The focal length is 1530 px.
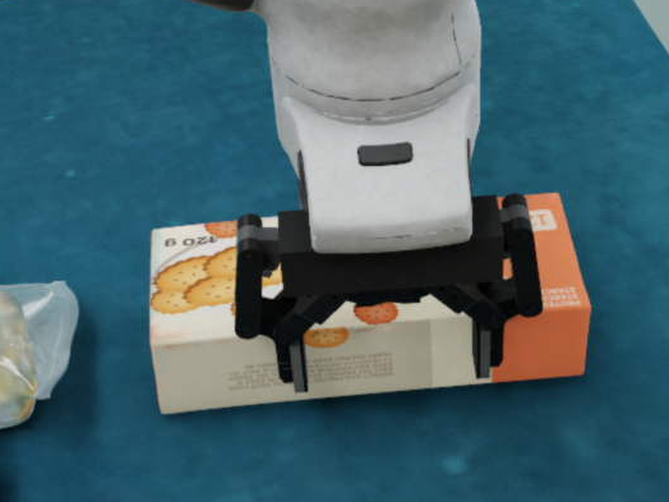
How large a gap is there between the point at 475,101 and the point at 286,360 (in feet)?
0.63

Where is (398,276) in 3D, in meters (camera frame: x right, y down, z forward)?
(0.026, 0.010, 0.622)

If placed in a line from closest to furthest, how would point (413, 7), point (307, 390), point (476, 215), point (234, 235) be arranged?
point (413, 7) < point (476, 215) < point (307, 390) < point (234, 235)

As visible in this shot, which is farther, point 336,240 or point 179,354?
point 179,354

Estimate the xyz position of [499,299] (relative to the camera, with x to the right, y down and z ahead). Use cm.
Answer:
(8.0, 2.3, 73.7)

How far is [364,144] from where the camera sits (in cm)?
60.5

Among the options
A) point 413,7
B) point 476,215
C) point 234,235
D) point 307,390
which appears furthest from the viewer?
point 234,235

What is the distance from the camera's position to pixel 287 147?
2.091ft

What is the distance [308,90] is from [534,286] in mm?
173

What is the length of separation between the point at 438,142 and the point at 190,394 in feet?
0.83

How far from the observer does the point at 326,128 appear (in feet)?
2.00

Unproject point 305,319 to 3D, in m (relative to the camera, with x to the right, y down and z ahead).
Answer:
(-0.014, 0.033, 0.730)

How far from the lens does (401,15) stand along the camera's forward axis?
0.58 m

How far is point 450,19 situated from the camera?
0.60 metres

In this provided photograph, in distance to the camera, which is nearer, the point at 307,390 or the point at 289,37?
the point at 289,37

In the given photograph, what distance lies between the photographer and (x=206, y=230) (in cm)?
82.8

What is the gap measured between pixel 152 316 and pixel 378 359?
0.387ft

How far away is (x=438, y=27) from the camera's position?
1.948 ft

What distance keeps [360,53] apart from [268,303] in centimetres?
18.7

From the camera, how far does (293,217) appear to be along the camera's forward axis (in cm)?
62.4

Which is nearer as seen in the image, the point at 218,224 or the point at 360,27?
the point at 360,27

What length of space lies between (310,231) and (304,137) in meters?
0.04

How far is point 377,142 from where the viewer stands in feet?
1.99
